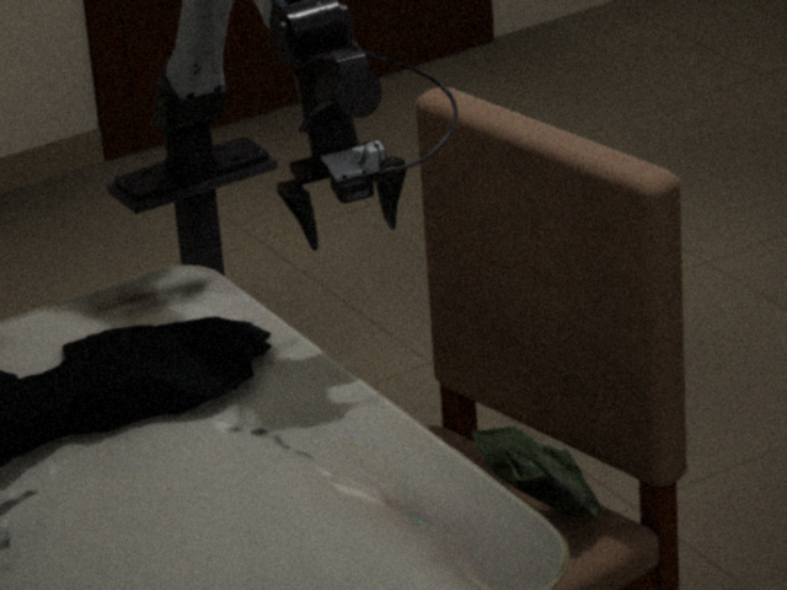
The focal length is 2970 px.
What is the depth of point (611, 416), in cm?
373.9
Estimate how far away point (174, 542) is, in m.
3.221
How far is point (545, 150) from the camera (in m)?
3.653
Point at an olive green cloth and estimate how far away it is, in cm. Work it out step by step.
Pixel: (517, 462)
Edge pixels: (472, 430), (598, 500)
Size in the image = √((598 - 472)² + (500 - 430)²) = 144 px
True size ≈ 19.2 cm
Depth = focal length · true size / size in the image = 2970 · 19.2 / 144 = 396.0 cm
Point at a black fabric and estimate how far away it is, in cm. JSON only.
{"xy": [205, 352], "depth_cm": 351.9}
